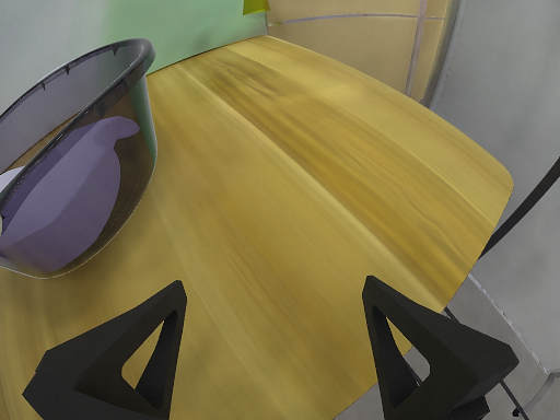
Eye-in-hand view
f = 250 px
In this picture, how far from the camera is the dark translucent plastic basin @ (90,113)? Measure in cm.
approximately 13.3 cm
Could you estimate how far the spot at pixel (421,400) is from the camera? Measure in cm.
approximately 5.6 cm
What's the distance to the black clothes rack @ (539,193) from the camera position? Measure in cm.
approximately 22.7 cm
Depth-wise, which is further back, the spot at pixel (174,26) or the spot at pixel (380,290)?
the spot at pixel (174,26)
